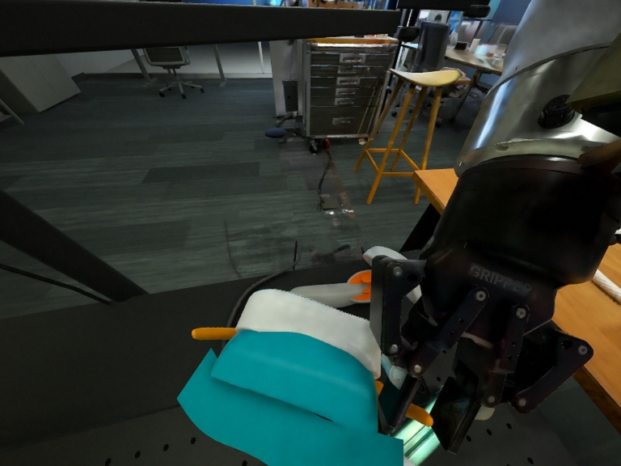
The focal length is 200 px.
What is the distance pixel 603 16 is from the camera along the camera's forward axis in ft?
0.308

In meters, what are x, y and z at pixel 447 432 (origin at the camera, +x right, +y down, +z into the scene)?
(0.090, 0.131, 0.128)

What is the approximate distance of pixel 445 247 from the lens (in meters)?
0.122

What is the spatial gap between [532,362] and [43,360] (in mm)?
514

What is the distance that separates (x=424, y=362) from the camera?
0.120 m

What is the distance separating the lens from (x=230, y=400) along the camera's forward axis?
154 mm

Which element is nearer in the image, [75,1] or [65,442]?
[75,1]

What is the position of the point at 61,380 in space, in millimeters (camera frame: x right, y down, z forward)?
(-305, 180, 239)

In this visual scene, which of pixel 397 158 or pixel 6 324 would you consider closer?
pixel 6 324

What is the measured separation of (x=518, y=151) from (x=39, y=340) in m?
0.545

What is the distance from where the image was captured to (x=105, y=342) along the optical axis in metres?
0.266

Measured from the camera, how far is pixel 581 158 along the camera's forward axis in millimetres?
92

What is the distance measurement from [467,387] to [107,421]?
0.357m

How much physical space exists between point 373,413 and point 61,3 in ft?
1.220

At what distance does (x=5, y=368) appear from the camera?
246 millimetres

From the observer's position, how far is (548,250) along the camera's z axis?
9.3 centimetres

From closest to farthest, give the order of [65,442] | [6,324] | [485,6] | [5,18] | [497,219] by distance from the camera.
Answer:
[497,219] → [5,18] → [65,442] → [6,324] → [485,6]
